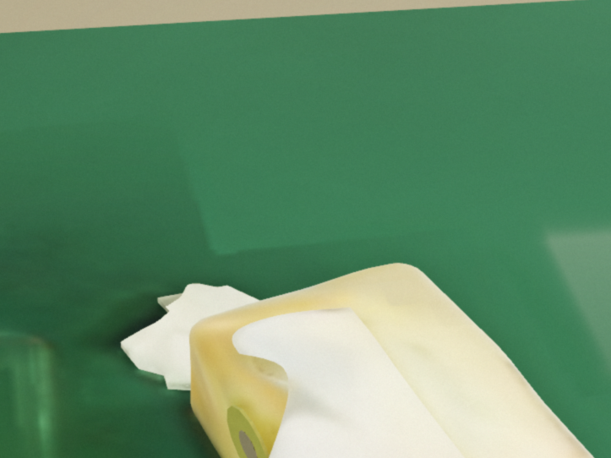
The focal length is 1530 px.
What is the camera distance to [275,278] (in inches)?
26.98

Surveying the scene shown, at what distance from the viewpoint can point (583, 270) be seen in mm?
698

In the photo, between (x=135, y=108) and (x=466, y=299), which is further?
(x=135, y=108)

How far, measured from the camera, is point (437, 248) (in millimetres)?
709

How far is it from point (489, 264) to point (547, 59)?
0.690 feet

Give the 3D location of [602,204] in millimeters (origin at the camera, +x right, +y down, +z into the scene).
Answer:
(145, -12, 745)

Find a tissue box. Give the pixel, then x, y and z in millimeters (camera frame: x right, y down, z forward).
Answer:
[399, 405], at (33, 62, 536)

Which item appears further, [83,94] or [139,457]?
[83,94]

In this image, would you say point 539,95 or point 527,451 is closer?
point 527,451

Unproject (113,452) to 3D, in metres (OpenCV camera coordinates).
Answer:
(-0.074, 0.086, 0.588)

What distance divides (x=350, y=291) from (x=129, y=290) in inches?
4.77

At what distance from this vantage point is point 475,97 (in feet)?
2.719

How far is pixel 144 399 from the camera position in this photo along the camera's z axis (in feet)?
2.016

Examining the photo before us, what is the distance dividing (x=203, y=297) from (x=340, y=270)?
0.071 meters

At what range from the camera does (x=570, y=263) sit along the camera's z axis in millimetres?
702

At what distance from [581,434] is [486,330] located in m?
0.073

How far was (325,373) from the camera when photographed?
1.773 feet

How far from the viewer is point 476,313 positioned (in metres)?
0.669
